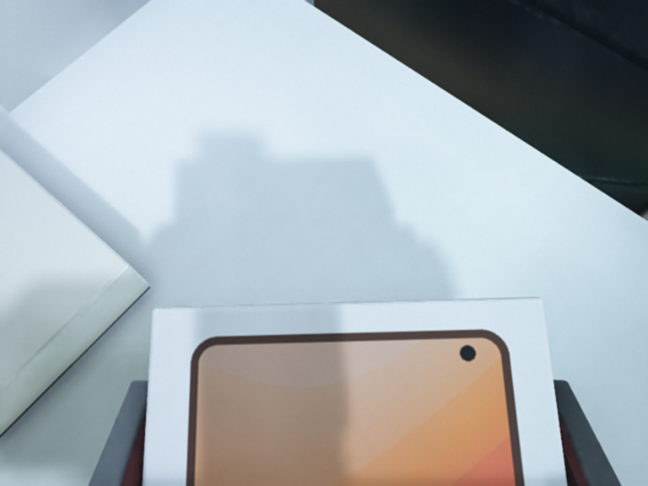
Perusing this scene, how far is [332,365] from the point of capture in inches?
4.23

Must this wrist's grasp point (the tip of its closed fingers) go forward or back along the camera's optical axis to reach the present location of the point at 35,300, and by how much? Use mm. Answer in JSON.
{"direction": "forward", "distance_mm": 54}

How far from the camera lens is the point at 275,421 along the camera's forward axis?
0.10 m

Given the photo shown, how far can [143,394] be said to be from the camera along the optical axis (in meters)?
0.12

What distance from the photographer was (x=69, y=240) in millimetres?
188

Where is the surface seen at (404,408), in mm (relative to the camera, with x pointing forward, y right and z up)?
(105, 16, -33)

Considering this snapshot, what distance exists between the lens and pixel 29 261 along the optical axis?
185 mm

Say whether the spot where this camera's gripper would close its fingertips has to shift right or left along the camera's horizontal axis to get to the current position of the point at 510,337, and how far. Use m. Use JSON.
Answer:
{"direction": "right", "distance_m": 0.032}

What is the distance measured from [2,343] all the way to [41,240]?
0.04m

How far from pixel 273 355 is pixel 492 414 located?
4.5 cm

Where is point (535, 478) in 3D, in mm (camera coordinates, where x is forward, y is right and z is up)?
(102, 40, -45)

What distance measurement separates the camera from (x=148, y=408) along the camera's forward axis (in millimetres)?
105

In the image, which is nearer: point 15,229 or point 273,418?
point 273,418

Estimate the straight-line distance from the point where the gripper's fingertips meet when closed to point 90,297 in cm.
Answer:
10.3

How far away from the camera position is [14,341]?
175 mm

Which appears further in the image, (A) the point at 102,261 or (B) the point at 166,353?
(A) the point at 102,261

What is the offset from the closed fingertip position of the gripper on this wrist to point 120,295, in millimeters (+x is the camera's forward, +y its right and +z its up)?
(68, -79, 20)

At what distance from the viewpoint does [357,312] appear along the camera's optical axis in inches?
4.34

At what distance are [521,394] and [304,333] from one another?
4.5 centimetres

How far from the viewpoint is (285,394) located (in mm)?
106

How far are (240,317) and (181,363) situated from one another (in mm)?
15

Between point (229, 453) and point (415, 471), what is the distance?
0.04m

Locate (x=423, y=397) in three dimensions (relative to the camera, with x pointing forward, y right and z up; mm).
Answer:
(106, 20, -31)

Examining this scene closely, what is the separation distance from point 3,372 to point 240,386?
0.11 m
